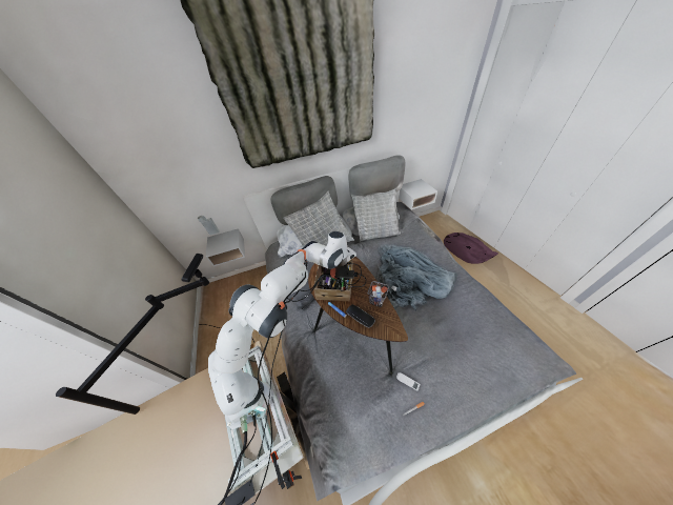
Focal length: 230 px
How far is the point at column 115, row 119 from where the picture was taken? That's 4.9 ft.
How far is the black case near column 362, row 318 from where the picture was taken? That's 3.8 ft.
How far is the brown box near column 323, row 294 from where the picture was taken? That's 4.1 ft.
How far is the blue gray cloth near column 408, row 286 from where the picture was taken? That's 5.9 ft.
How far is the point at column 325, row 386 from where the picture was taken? That's 4.7 ft.
